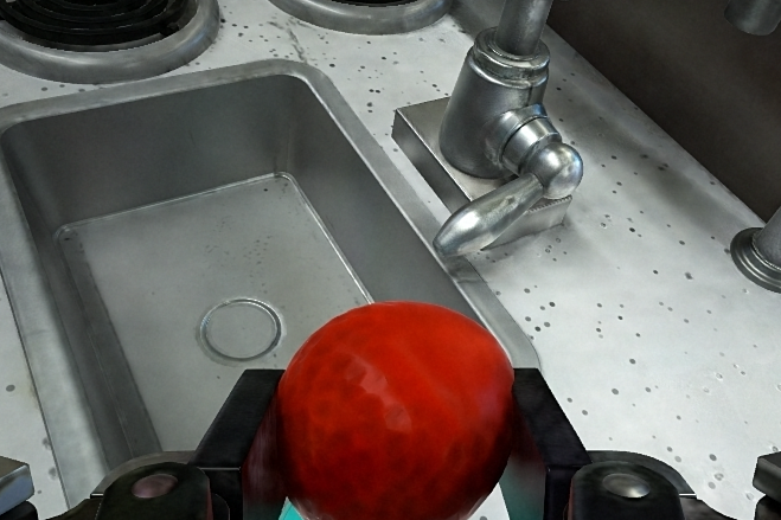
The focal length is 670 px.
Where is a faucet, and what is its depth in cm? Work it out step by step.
Location: (520, 10)
Edges: (505, 2), (547, 16)
Apparent size = sqrt((547 - 505)^2 + (16 - 2)^2) = 44 px
Physical size ≈ 1.8 cm
Depth = focal length * physical size / apparent size = 670 * 1.8 / 44 = 27.4 cm
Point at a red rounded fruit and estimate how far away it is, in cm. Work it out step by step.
Location: (415, 389)
Edges: (276, 427), (514, 427)
Apparent size = 514 - 276 = 238 px
Physical size ≈ 3.6 cm
Depth = focal length * physical size / apparent size = 670 * 3.6 / 238 = 10.1 cm
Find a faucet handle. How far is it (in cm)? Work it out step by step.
Location: (533, 155)
Edges: (449, 256), (563, 143)
Apparent size = sqrt((563 - 449)^2 + (256 - 143)^2) = 161 px
Physical size ≈ 6.9 cm
Depth = focal length * physical size / apparent size = 670 * 6.9 / 161 = 28.7 cm
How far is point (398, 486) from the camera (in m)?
0.093
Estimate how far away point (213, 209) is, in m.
0.400
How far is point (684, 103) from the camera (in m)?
0.385
